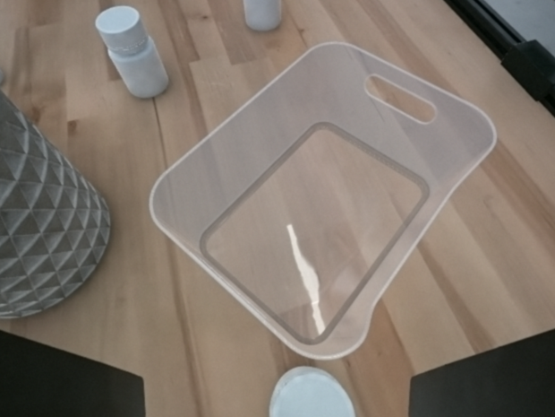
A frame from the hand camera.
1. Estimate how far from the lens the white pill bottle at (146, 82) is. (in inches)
12.2 inches
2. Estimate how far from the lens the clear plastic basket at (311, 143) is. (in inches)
11.6 inches
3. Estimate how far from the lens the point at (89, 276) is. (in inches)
9.5 inches
